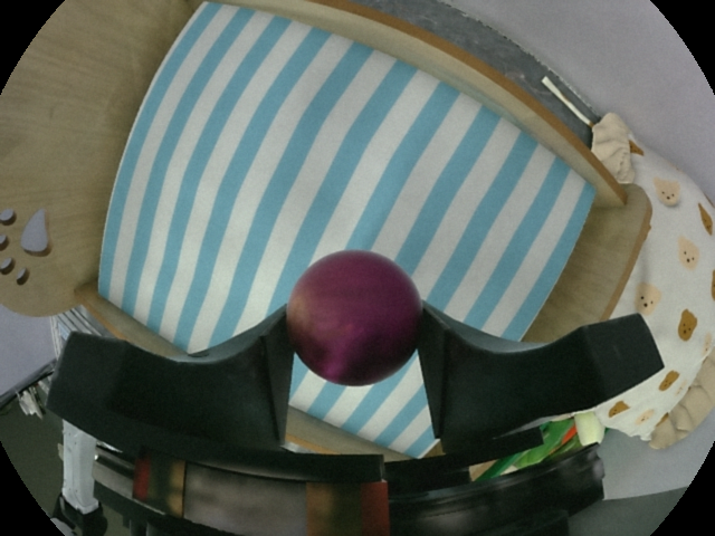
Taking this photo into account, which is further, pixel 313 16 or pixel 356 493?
pixel 313 16

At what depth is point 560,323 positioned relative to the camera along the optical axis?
20.2 centimetres

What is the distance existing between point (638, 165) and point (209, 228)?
51.0cm

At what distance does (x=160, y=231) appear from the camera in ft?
0.69

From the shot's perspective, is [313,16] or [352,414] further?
[352,414]

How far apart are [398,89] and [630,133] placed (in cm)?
37.8

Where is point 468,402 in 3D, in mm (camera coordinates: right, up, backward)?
(35, -43, -75)

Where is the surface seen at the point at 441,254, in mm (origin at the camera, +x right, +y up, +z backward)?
(67, 11, -212)

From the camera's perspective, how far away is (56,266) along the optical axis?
158 mm

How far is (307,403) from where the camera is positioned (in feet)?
0.81

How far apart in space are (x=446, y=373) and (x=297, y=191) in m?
0.17

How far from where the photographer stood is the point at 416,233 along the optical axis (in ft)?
0.69

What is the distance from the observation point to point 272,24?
6.36 inches

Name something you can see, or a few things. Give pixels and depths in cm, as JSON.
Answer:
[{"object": "purple onion", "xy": [340, 322], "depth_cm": 10.1}]

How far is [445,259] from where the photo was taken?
21.2 centimetres

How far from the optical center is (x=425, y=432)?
0.796ft

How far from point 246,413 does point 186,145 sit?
8.78 inches

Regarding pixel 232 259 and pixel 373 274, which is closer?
pixel 373 274
